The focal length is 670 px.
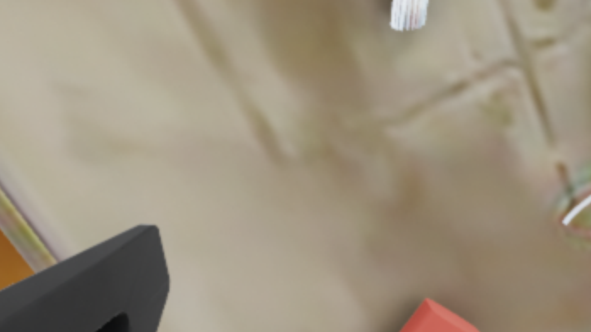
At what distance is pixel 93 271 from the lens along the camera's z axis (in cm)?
9.9

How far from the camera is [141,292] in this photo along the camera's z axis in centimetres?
11.4

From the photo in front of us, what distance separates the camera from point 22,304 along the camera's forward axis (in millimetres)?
87

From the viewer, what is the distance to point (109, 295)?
104 mm

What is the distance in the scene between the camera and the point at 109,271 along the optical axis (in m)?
0.103
